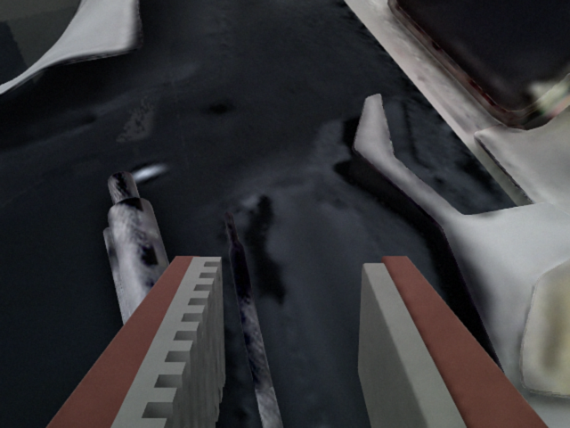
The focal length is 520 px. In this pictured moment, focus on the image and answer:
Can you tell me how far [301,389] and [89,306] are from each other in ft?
0.158

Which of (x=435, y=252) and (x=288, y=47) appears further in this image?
(x=288, y=47)

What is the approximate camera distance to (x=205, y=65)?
159mm

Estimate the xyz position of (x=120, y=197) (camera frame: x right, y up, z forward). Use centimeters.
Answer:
(-3.7, 0.4, 11.8)

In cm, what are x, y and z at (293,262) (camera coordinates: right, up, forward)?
(0.2, -1.1, 12.0)

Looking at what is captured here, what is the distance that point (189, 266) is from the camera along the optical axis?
2.82 inches

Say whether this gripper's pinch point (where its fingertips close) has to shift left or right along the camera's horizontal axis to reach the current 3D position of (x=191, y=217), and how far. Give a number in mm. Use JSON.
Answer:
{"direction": "left", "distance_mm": 23}

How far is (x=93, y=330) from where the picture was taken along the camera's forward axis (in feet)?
0.356

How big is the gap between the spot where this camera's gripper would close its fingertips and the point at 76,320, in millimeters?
55

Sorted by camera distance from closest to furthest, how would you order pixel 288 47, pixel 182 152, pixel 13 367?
pixel 13 367
pixel 182 152
pixel 288 47

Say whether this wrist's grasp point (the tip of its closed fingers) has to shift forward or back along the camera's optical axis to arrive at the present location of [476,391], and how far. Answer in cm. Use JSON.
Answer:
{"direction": "back", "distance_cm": 3.4}

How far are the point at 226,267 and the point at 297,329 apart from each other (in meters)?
0.021

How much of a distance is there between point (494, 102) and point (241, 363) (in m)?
0.107

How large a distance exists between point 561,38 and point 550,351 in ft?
0.304

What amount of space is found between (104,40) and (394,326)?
0.115 m

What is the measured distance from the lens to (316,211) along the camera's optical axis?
0.421 feet

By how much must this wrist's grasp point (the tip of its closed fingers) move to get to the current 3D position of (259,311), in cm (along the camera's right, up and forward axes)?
(-0.6, -0.5, 3.4)

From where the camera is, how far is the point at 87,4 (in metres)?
0.157

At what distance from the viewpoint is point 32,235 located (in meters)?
0.121

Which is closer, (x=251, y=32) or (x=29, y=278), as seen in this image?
(x=29, y=278)

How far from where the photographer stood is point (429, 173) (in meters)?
0.137

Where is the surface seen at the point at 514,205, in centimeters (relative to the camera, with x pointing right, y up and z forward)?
(5.8, 0.2, 13.2)

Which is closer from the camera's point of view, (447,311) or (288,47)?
(447,311)

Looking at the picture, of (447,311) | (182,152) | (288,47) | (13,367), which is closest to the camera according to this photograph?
(447,311)

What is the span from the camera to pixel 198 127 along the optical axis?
0.470ft

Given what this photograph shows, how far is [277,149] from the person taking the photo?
0.459 feet

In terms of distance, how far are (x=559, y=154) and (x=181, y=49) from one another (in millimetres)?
117
